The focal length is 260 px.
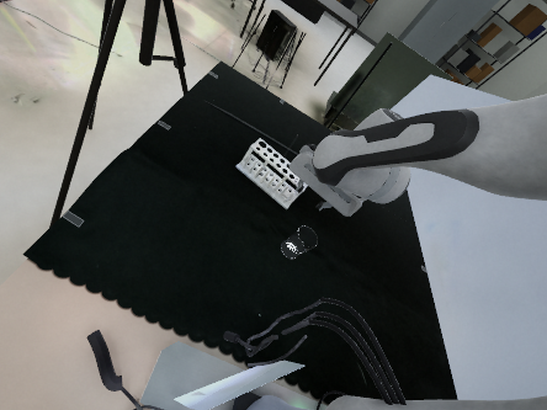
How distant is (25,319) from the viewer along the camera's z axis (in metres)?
0.425

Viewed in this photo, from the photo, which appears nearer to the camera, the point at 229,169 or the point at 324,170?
the point at 324,170

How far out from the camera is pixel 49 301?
45.5 centimetres

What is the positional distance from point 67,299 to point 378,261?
3.062 feet

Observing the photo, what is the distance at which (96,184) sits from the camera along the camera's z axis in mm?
609

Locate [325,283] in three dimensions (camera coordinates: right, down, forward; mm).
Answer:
(153, 236, 810)

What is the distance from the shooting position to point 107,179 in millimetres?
629

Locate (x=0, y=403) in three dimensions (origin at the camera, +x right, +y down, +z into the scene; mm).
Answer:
(-417, 302, 367)

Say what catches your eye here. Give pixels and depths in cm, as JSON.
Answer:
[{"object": "white test tube rack", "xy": [280, 195], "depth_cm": 88.1}, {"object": "clear glass beaker", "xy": [303, 237], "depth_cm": 79.0}]

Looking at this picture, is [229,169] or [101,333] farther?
[229,169]

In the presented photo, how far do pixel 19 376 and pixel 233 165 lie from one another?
0.695 m

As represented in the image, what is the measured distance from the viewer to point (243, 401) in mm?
505

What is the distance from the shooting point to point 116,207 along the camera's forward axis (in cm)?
60.4

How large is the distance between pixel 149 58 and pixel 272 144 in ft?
1.717

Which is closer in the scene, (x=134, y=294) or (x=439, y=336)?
(x=134, y=294)

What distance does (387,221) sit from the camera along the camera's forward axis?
116.2 centimetres

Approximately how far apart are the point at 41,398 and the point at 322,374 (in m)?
0.563

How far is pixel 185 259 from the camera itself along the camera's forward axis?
24.68 inches
